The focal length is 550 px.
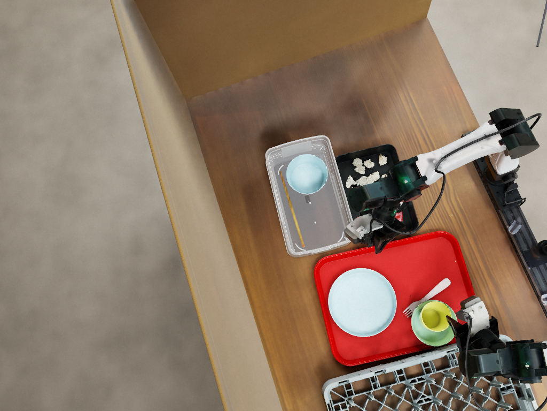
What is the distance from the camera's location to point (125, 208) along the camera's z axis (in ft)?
8.044

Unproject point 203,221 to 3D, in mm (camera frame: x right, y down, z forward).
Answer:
(-145, 33, 1135)

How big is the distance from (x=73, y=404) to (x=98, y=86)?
1.430 m

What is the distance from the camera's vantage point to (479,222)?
1552 millimetres

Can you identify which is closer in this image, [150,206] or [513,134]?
[513,134]

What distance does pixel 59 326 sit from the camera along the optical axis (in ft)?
7.675

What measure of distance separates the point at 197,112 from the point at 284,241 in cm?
49.0

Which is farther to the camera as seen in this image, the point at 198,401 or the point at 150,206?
the point at 150,206

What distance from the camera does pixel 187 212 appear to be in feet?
3.147

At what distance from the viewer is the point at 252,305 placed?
154.1 cm

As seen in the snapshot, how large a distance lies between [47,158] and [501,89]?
209.8 centimetres

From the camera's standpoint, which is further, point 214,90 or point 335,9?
point 214,90

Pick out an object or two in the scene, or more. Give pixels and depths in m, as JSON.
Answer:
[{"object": "yellow cup", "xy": [439, 311], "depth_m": 1.470}, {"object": "light blue plate", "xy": [369, 303], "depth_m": 1.511}, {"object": "light blue bowl", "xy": [309, 176], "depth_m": 1.613}, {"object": "gray dishwasher rack", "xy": [443, 350], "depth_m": 1.399}, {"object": "white fork", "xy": [435, 289], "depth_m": 1.503}]

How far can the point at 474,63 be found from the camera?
2504mm

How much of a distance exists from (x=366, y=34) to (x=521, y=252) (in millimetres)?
791

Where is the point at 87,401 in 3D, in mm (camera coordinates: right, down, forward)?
(-764, 804, 2251)

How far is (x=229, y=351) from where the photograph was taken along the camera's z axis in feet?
2.974

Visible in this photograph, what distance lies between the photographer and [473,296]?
1264 millimetres
